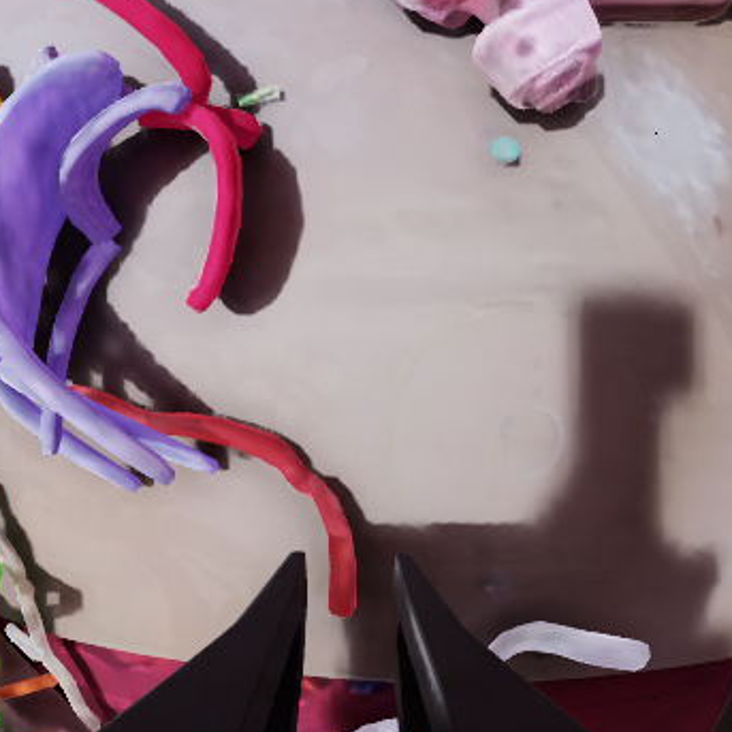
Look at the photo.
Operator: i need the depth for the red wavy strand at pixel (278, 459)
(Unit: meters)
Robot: 0.114 meters
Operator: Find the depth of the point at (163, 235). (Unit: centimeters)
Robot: 11.5 centimeters
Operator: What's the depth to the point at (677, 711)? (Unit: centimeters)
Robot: 13.6 centimeters
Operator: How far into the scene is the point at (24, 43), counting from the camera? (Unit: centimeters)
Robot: 10.8 centimeters
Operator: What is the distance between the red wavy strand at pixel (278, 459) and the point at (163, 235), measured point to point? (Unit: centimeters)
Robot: 6.2 centimeters
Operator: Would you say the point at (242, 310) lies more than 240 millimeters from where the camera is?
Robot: no
